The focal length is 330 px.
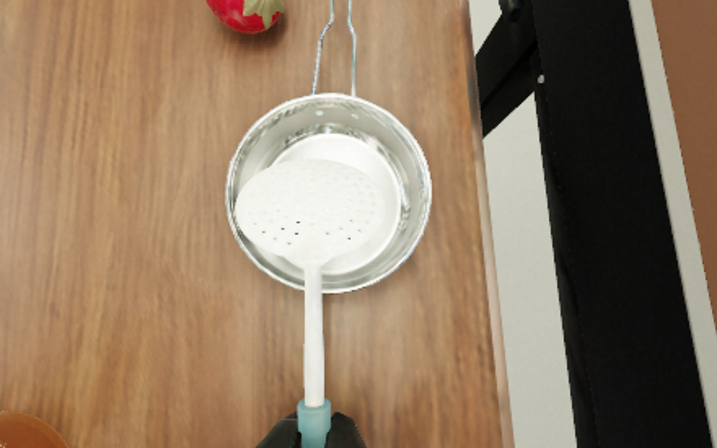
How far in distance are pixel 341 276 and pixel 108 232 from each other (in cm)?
12.8

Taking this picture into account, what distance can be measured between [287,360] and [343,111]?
131mm

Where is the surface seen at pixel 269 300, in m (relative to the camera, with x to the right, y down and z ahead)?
(-0.047, 0.041, 0.172)

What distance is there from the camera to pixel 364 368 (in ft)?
0.556

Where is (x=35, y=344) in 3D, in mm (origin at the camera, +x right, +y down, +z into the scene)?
(-166, 62, 161)

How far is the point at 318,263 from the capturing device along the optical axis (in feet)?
0.358

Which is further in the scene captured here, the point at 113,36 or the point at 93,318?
the point at 113,36

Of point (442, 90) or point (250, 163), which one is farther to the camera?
point (442, 90)

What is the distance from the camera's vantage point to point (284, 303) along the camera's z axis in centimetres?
17.2

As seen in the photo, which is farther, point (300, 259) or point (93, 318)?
point (93, 318)

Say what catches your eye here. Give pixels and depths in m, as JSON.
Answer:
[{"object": "white skimmer", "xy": [329, 189], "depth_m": 0.134}]

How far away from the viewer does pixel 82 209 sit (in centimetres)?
17.3

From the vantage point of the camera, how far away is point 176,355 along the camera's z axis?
16.5 centimetres

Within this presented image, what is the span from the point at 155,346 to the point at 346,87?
17.5cm

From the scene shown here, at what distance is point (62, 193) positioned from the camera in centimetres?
17.3

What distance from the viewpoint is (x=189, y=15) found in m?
0.193

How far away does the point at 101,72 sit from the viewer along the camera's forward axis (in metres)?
0.185

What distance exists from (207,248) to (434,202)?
0.414 ft
